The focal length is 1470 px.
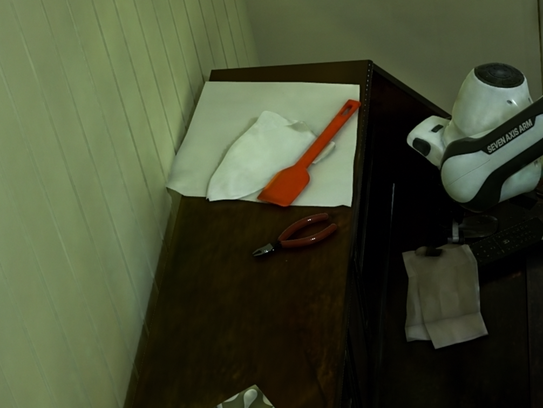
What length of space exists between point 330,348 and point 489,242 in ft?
1.753

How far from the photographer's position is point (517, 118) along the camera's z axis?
72.26 inches

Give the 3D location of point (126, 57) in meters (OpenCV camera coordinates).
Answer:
(-0.204, -0.205, 2.058)

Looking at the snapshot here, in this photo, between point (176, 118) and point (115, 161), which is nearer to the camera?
point (115, 161)

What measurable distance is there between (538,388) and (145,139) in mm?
682

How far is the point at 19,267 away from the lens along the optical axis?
5.264ft

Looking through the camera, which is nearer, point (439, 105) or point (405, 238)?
point (405, 238)

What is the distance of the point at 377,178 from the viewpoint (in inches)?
100.31

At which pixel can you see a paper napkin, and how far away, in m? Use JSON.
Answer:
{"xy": [443, 285], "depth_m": 2.231}

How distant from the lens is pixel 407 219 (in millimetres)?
2479

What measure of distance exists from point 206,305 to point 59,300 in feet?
1.120

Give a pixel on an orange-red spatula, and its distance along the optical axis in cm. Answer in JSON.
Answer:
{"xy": [285, 185], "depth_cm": 217.8}

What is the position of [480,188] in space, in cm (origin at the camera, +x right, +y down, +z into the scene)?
(27.1, -2.0, 190.5)

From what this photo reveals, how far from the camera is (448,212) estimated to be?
2.132 m

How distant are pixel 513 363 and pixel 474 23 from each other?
2.887 feet

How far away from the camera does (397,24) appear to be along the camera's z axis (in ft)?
9.453

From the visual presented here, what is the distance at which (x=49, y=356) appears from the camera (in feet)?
5.522

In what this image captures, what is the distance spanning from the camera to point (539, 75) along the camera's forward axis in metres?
2.914

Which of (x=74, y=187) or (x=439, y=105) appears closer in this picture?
(x=74, y=187)
